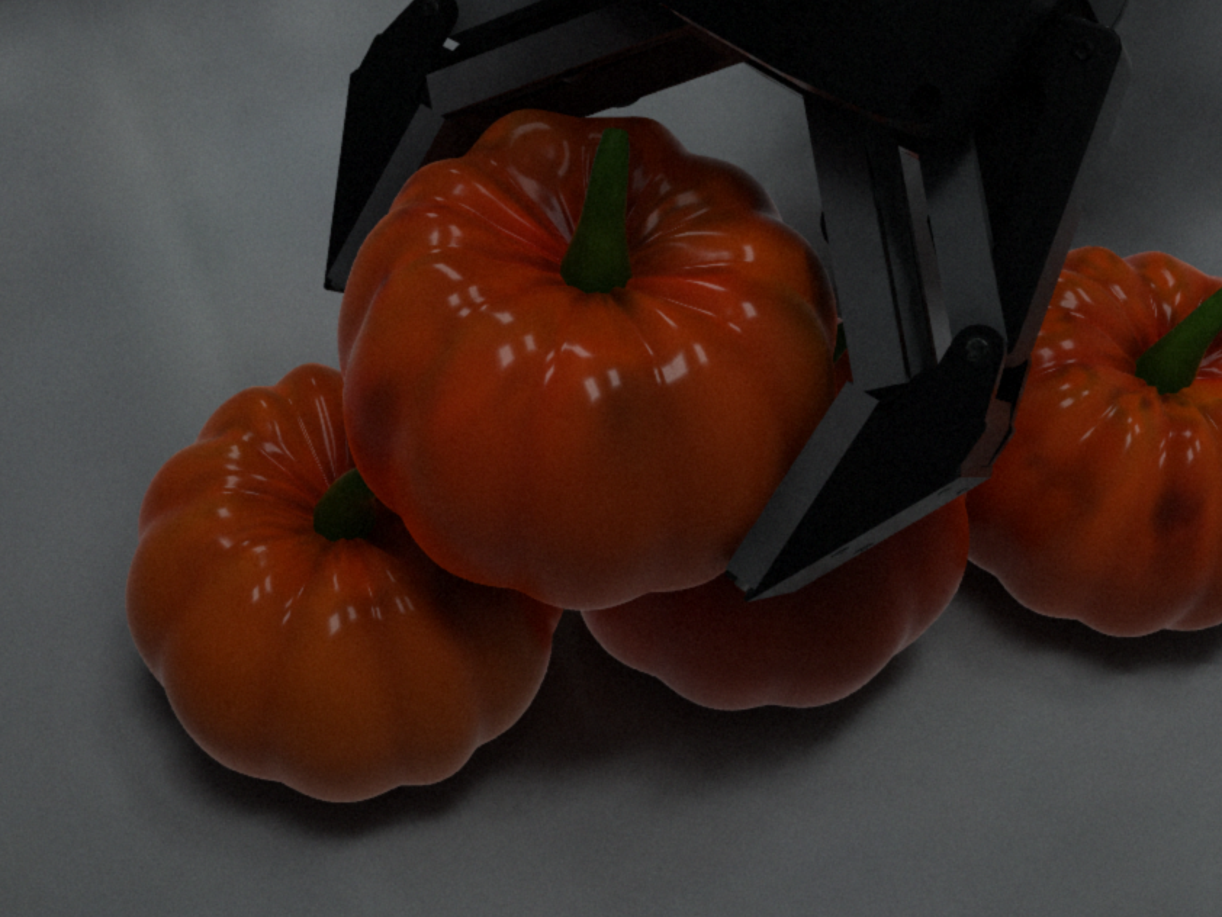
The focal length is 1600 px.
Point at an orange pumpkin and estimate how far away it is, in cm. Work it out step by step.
Location: (611, 299)
Endpoints: (441, 567), (704, 155)
Size in pixels = √((704 - 441)² + (567 - 155)²) = 489 px
True size ≈ 8.2 cm
Distance from the camera = focal length × true size / size in pixels = 1600 × 8.2 / 489 = 26.8 cm
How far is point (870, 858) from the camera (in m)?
0.323
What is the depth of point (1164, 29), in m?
0.483
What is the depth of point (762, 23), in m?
0.244
